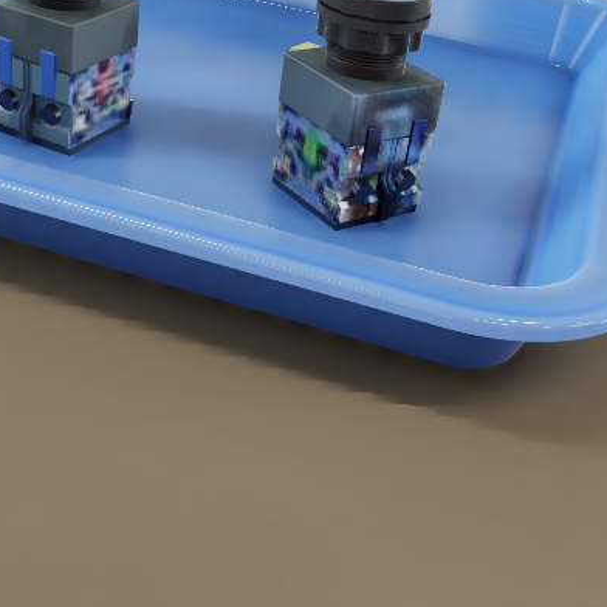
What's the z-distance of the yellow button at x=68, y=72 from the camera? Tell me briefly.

The camera is 27.6 centimeters from the yellow button at x=68, y=72.

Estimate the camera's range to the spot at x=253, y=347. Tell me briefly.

23.1 centimeters or so.

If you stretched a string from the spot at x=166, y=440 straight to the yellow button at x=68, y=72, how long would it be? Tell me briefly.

Just about 12.0 centimeters.

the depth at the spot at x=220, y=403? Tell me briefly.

The camera is 21.3 centimeters from the spot at x=220, y=403.

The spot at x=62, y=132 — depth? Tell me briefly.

I'd estimate 28.6 centimeters.

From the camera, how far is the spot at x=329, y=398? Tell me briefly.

Roughly 21.9 centimeters from the viewpoint.

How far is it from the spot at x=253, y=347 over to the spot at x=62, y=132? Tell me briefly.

That's roughly 9.7 centimeters.

